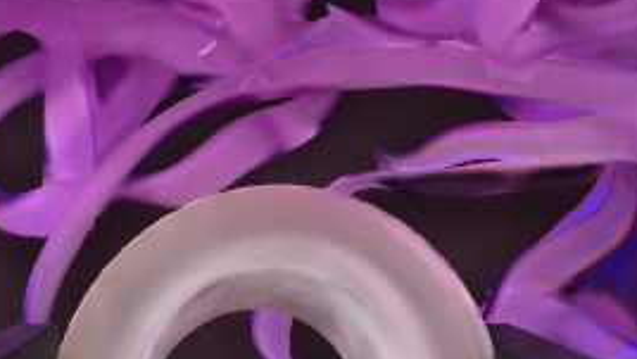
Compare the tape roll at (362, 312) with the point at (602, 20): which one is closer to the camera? tape roll at (362, 312)
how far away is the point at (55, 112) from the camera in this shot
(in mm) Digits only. 160
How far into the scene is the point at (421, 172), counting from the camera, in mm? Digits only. 148
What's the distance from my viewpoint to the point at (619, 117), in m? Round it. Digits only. 0.15
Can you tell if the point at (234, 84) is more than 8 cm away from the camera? Yes
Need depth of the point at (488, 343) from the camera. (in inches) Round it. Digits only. 4
